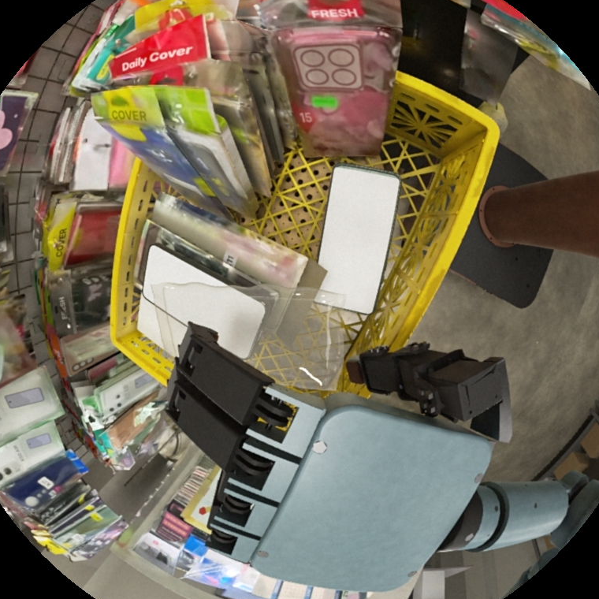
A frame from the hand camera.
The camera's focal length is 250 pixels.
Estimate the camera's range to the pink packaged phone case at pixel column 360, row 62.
0.123 meters.
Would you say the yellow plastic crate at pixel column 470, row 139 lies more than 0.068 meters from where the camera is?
Yep.
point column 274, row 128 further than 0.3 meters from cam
Nope.
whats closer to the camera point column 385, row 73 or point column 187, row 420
Point column 187, row 420.
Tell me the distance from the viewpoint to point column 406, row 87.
0.142 meters.
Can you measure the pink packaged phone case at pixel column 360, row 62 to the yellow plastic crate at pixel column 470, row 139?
0.126 meters.
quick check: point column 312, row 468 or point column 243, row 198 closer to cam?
Point column 312, row 468.
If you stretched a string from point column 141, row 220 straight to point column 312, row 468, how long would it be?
0.315 meters.
